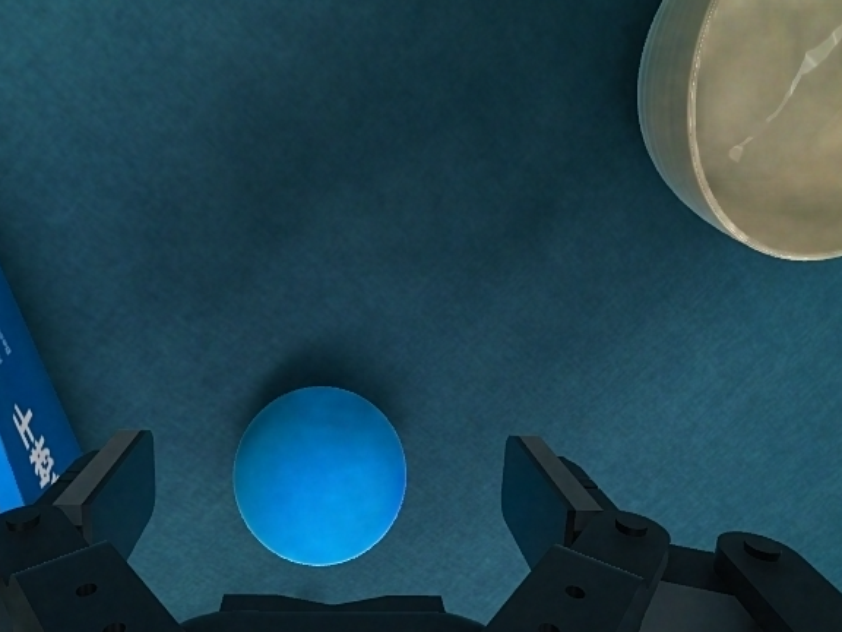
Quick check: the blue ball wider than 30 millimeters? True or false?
true
